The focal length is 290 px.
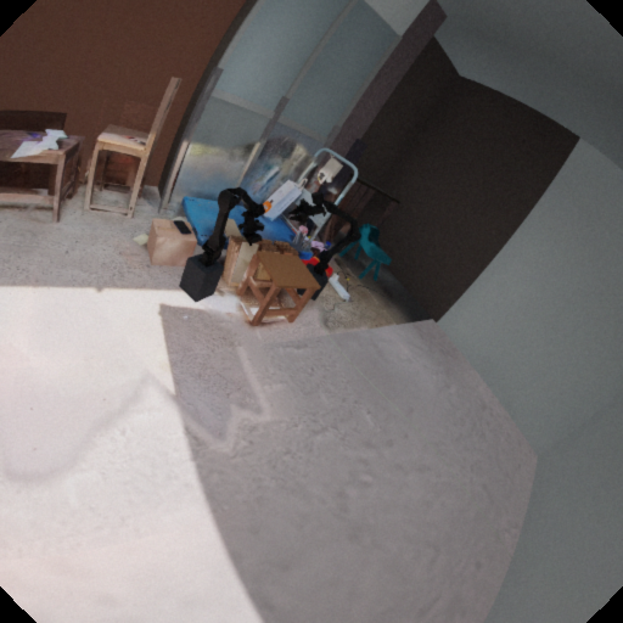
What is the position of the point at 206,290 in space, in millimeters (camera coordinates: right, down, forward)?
(-538, -109, 1394)

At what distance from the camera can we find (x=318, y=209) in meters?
1.596

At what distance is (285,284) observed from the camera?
135.0 cm

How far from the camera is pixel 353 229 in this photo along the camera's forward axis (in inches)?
66.79

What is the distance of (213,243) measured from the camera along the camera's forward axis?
1281 millimetres

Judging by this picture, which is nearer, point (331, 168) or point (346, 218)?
point (346, 218)

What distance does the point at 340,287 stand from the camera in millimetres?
2253

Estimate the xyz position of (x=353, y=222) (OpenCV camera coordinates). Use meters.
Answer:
(0.256, -0.545, 1.673)

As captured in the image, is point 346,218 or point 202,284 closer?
point 202,284

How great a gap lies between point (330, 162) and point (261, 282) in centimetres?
110.2

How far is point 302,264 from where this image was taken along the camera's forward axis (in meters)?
1.585

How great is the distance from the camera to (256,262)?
1.457 m

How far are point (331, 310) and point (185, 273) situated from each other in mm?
1021

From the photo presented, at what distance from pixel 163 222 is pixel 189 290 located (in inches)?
17.66

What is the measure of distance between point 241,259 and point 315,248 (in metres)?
0.898

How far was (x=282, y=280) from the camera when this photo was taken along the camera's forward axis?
4.465 ft

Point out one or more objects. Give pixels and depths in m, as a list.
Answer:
- low stool (280, 264): 1.456 m
- brown cardboard box (175, 242): 1.383 m
- white paper packaging (285, 191): 2.044 m

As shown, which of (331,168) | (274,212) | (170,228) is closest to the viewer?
(170,228)
